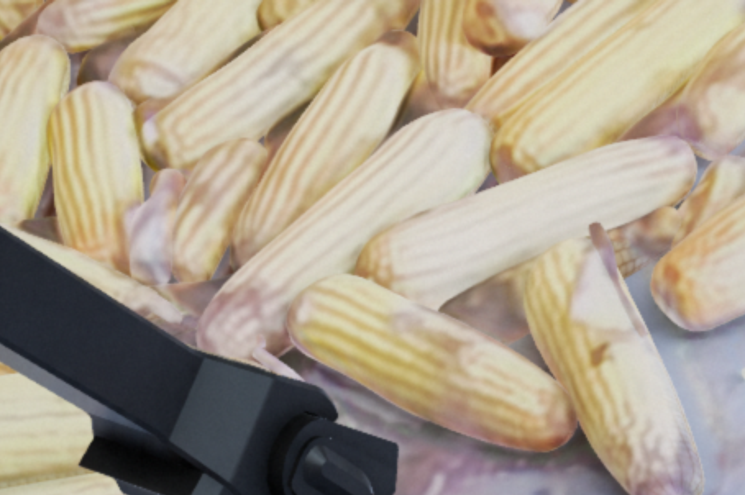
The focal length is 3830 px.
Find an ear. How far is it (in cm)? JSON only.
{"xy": [337, 335], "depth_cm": 190.2}
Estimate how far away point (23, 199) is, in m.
2.062
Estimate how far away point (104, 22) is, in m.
2.227
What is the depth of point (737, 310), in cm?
190.5
